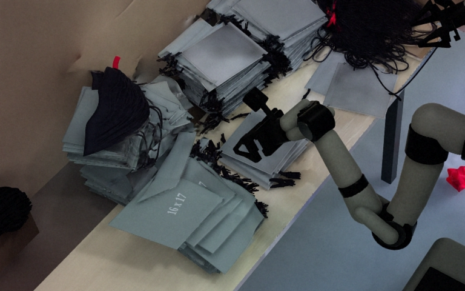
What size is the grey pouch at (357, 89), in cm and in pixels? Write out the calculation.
Actual size ≈ 17.0 cm
Opposite edges: (330, 83), (391, 97)
Size in the image = √((391 − 330)² + (97 − 83)²) = 63 px
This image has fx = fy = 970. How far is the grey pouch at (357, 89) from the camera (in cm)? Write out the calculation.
Distance from the camera = focal length × actual size / size in the image = 970 × 17.0 / 63 = 261.7 cm
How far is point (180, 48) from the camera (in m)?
2.60
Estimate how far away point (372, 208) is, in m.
2.07
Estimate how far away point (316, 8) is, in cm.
270.8
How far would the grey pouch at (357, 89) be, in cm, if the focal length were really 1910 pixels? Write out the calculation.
Distance from the camera = focal length × actual size / size in the image = 1910 × 17.0 / 63 = 515.4 cm
